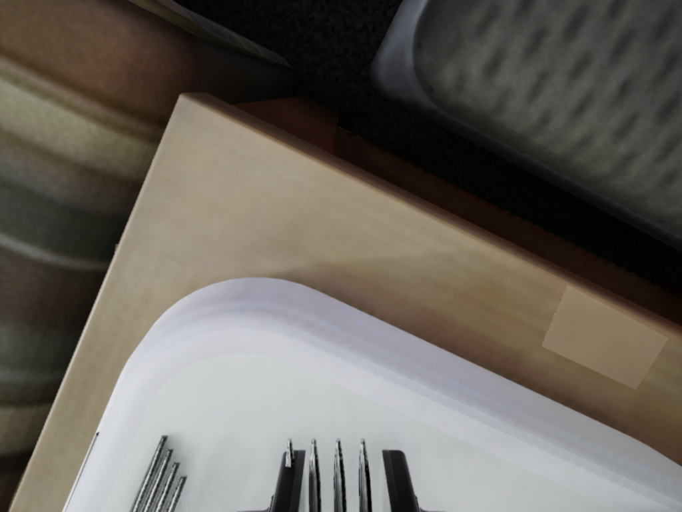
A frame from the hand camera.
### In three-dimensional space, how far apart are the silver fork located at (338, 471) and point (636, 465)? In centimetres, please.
11.6

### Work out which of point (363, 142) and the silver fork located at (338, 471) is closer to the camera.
silver fork located at (338, 471)

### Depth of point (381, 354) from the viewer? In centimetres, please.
19.2

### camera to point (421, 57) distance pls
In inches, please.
9.6

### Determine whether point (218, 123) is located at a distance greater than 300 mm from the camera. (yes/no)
No.

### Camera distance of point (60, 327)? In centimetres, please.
25.8

